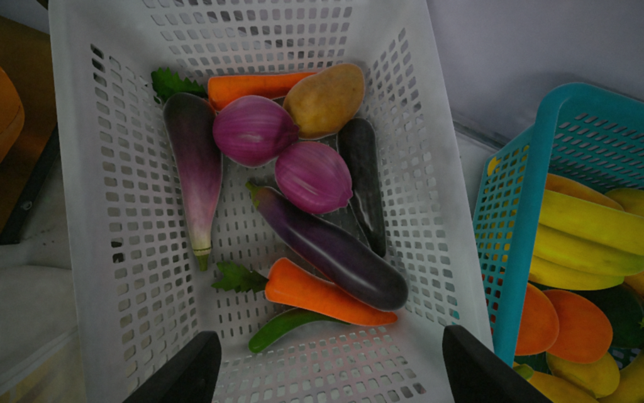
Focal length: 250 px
- Euclidean the brown potato located at column 322, row 99–the teal plastic basket located at column 549, row 113: 186 millimeters.
- the dark purple eggplant located at column 353, row 263 distance from viewpoint: 224 millimeters.
- the brown potato located at column 322, row 99 depth (from camera): 229 millimeters.
